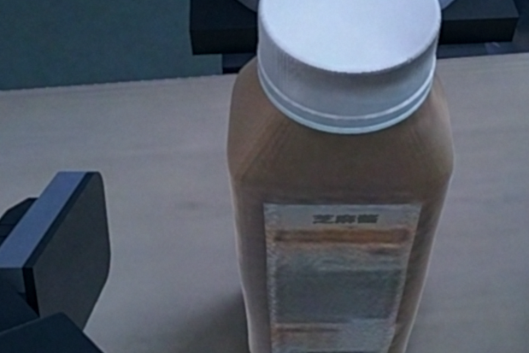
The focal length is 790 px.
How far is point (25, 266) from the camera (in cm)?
11.0
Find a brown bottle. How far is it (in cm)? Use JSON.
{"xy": [314, 288], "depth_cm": 24.0}
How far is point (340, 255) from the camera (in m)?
0.224
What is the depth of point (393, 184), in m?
0.198
